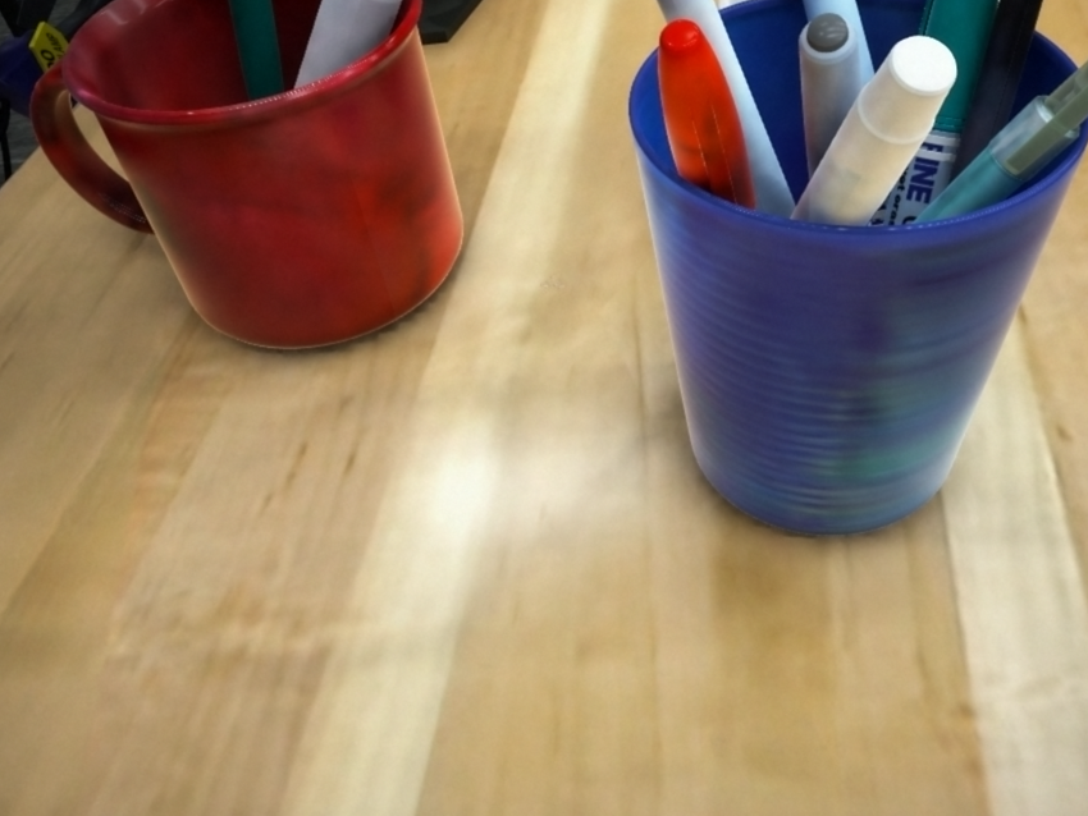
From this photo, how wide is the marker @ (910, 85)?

About 1.1 centimetres.

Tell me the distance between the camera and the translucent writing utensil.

About 17.3 centimetres.

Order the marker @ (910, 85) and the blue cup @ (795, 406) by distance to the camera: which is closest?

The marker.

